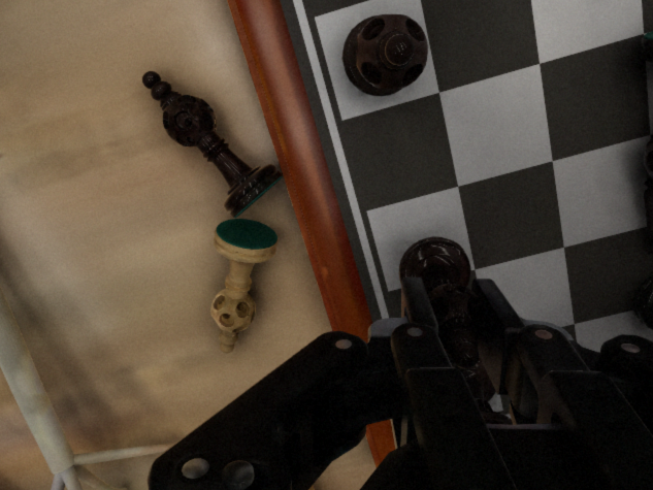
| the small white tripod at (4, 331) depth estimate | 222 mm |
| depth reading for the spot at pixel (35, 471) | 283 mm |
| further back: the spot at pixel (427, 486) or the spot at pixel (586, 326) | The spot at pixel (586, 326) |
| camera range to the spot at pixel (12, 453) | 279 mm |
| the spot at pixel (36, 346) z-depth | 254 mm |
